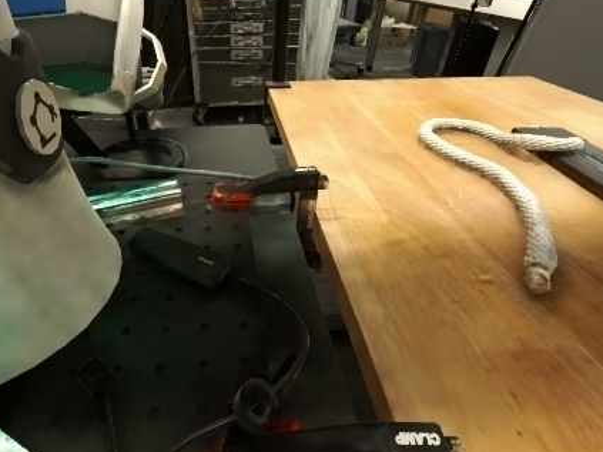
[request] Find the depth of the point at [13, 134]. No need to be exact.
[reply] about 12 cm
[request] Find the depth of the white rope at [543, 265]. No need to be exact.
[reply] about 32 cm
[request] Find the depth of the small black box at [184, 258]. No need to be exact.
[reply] about 24 cm
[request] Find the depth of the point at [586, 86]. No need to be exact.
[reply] about 98 cm
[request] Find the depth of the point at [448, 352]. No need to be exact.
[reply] about 26 cm
